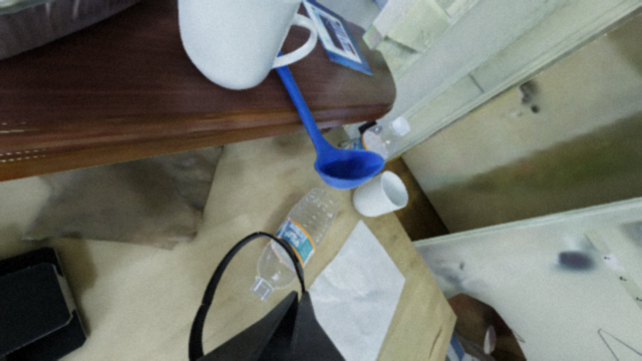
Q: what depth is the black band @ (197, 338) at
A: roughly 8.6 centimetres
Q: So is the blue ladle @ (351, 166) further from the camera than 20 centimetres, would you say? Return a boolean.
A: true
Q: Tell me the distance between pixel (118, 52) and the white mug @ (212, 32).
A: roughly 8.2 centimetres
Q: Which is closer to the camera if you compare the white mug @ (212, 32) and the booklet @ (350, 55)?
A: the white mug
